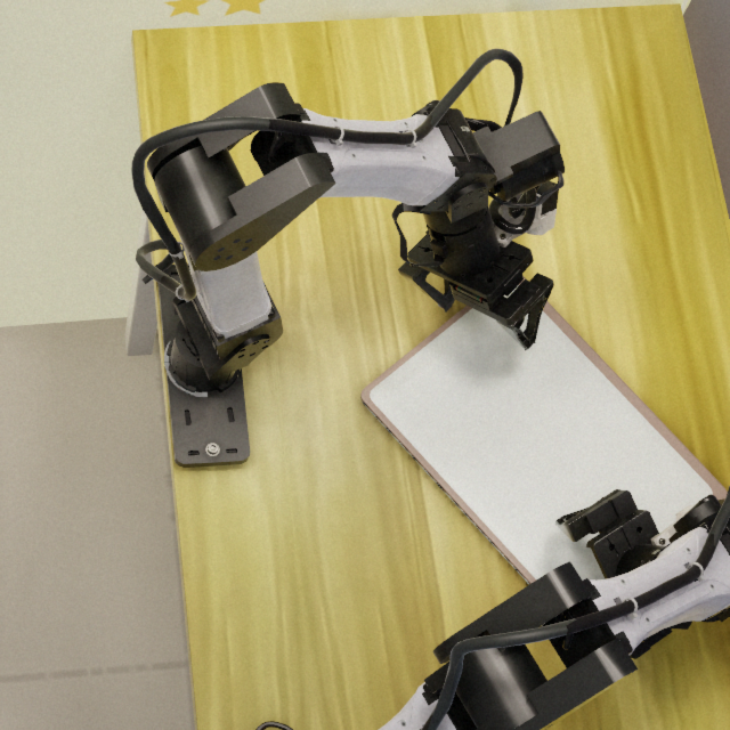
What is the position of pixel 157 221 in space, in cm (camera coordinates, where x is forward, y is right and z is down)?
(154.9, -15.9, -11.0)

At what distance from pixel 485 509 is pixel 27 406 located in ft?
3.091

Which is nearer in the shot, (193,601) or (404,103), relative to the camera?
(193,601)

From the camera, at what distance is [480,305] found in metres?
1.809

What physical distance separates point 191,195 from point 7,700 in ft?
3.798

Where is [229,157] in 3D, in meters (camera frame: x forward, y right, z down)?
(1.538, -0.103, -0.158)

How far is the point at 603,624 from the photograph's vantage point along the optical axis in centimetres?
144.6

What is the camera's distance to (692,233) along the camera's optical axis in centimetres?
203.7

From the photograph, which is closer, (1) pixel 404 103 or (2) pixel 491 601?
(2) pixel 491 601

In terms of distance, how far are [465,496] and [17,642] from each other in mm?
858

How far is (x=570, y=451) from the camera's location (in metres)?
1.910

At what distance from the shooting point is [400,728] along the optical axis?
1510 millimetres

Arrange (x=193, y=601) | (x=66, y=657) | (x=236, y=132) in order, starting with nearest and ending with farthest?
1. (x=236, y=132)
2. (x=193, y=601)
3. (x=66, y=657)

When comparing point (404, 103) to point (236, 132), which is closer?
point (236, 132)

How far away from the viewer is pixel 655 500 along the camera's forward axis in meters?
1.906

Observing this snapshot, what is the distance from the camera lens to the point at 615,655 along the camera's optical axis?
142.5cm

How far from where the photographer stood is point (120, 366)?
2675mm

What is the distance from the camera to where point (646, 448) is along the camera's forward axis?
192.5 cm

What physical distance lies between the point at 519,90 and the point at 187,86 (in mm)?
365

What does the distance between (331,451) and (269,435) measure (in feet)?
0.195

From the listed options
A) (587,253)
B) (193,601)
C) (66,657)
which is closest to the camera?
(193,601)

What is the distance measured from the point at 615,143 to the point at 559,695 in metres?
0.790

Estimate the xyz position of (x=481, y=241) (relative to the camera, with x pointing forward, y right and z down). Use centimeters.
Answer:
(178.7, 10.3, -10.9)
